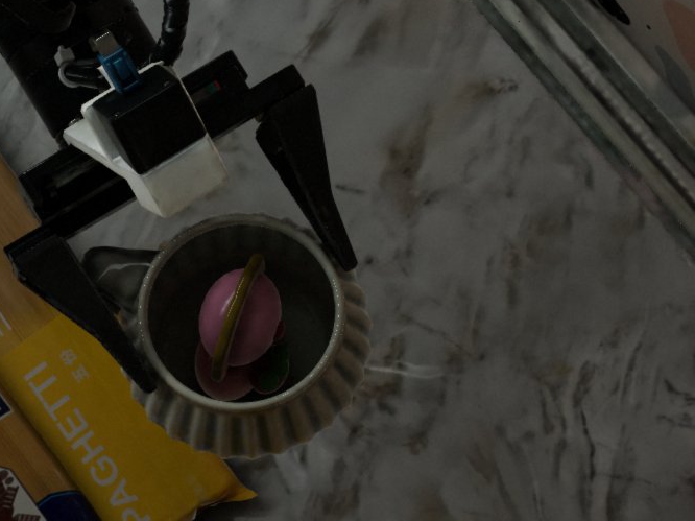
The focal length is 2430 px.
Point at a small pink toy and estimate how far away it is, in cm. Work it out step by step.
Pixel: (228, 310)
Edges: (200, 334), (282, 320)
Size in the image = sqrt((282 - 200)^2 + (334 - 320)^2) = 83 px
Actual size ≈ 3.5 cm
Distance = focal length * actual size / size in the image = 2430 * 3.5 / 83 = 102.5 cm
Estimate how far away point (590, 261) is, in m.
1.358
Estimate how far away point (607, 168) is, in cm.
137.1
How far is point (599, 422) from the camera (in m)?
1.337
